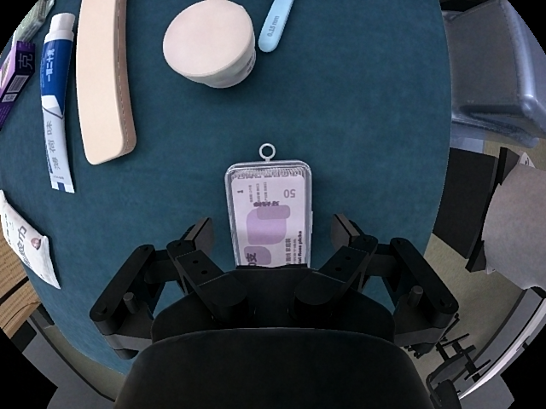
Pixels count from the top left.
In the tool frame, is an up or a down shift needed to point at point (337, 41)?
up
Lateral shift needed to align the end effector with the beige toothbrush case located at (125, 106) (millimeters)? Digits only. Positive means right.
-119
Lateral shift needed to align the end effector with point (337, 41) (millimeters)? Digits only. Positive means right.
51
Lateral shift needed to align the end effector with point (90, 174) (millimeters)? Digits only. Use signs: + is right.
-184
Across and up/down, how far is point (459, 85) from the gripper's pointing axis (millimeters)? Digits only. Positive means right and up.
(326, 187)
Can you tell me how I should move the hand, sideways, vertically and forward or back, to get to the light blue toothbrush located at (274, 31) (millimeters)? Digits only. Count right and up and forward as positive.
(2, 146, 12)
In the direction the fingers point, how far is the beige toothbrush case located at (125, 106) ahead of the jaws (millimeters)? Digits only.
9
